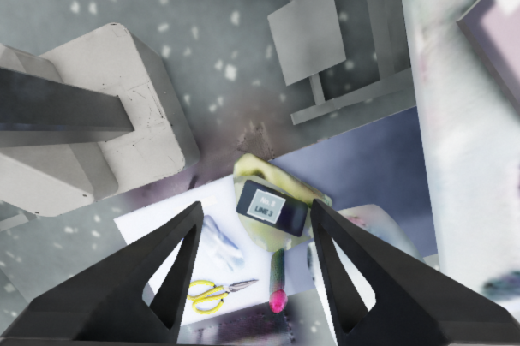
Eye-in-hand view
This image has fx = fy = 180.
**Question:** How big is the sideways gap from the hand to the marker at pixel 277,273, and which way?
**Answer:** Right by 2.1 in

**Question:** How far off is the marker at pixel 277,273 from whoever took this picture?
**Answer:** Approx. 16.5 in

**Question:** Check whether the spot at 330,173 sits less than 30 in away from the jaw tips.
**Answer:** Yes

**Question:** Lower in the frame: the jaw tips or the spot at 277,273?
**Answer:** The spot at 277,273

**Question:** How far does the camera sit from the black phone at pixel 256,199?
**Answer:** Approx. 14.9 in

